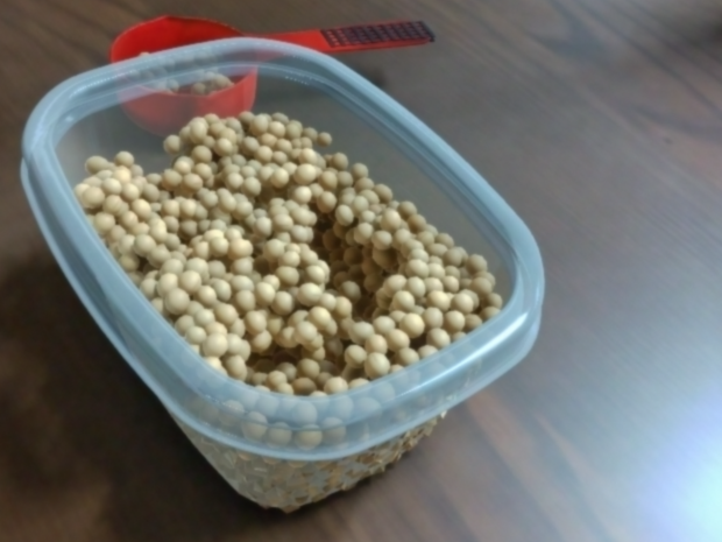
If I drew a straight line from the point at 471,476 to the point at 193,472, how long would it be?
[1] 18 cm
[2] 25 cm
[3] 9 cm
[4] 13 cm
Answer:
[3] 9 cm
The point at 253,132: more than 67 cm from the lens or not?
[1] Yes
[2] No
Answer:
[2] No
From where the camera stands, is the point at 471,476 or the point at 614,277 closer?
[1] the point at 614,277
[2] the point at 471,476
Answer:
[2] the point at 471,476
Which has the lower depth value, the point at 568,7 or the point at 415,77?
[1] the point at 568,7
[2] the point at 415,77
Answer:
[2] the point at 415,77
